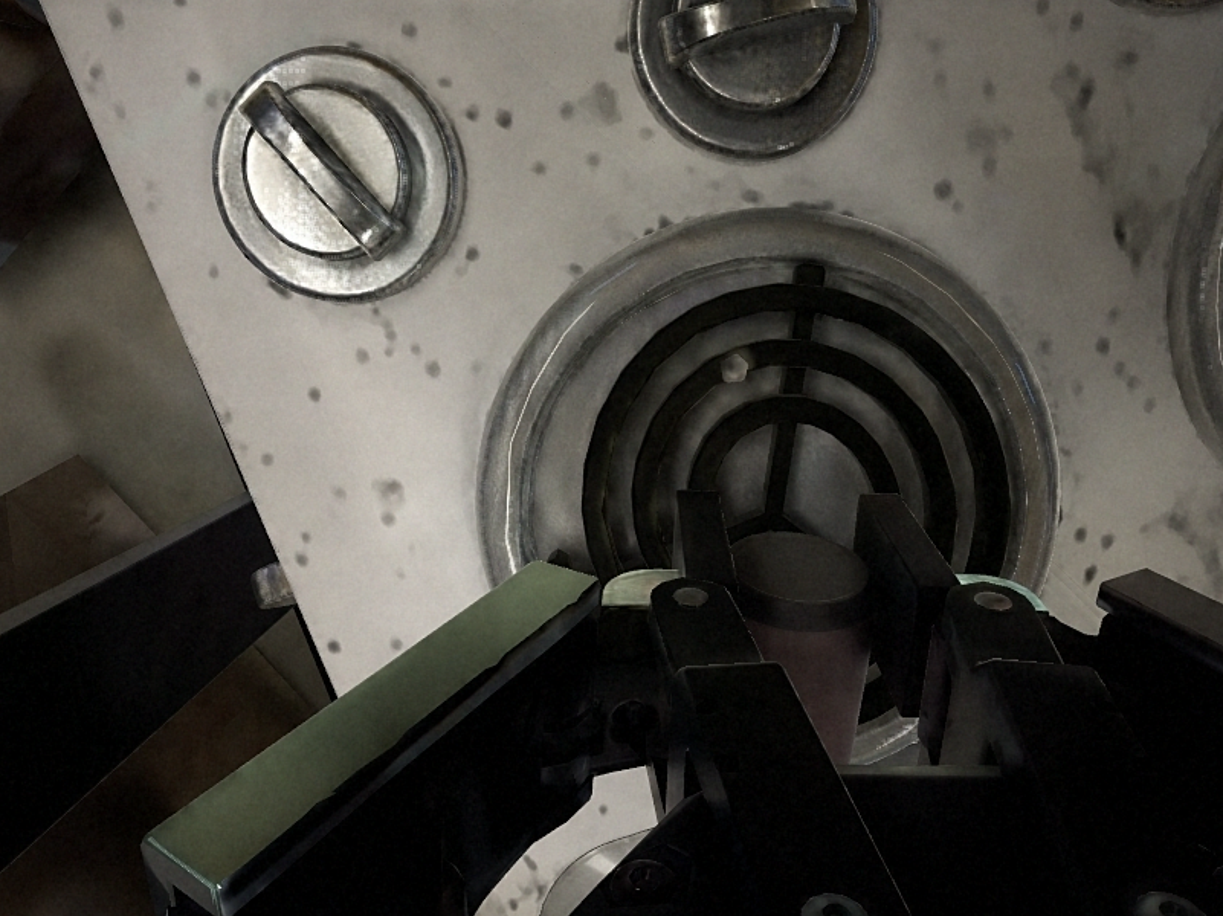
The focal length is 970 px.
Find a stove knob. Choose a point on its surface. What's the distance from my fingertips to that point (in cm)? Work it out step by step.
Where the fingertips would meet: pixel (783, 534), depth ≈ 17.1 cm
Stove knob: pixel (348, 182), depth ≈ 19.6 cm
Forward = object depth − fingertip depth = 19.6 − 17.1 = 2.5 cm
Right of the fingertips ≈ -8.5 cm
Down from the fingertips ≈ -7.0 cm
Distance = √(forward² + right² + down²) = √(2.5² + (-8.5)² + (-7.0)²) = 11.3 cm
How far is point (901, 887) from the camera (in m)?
0.082
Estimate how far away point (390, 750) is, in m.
0.088
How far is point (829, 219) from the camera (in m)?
0.208
